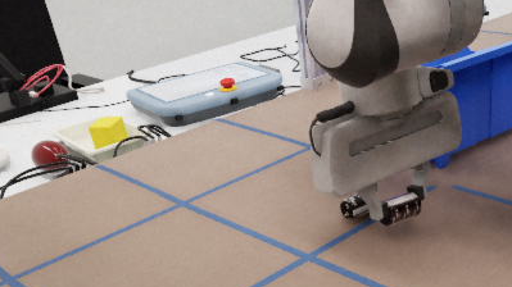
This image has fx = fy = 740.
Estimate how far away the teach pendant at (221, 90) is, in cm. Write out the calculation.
Real size ~ 31.1 cm
Opposite edges: (140, 112), (282, 75)
Size in the image = sqrt((282 - 140)**2 + (112 - 75)**2) = 147 px
Depth = focal length * real size / size in the image = 740 * 31.1 / 147 = 156.6 cm
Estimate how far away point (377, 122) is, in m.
0.794
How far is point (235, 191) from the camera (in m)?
1.006
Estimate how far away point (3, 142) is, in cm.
150.5
